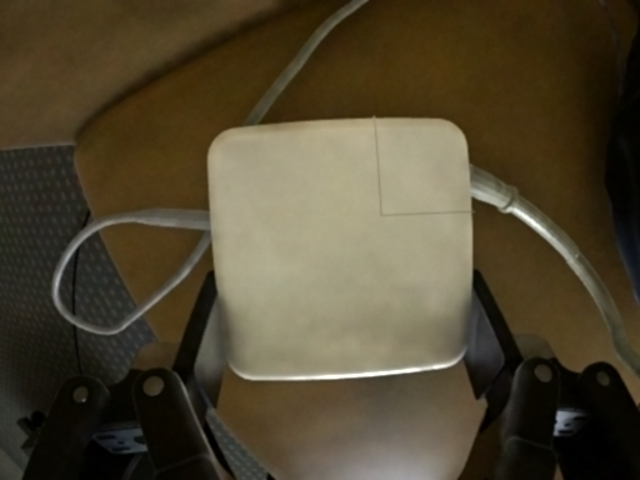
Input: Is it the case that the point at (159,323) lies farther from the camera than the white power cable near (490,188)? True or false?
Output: true
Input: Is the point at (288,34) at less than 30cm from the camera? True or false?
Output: true
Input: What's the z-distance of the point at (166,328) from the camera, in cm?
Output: 15.6cm
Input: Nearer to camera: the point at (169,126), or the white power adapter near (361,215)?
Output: the white power adapter near (361,215)
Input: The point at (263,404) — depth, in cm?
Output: 16.2cm
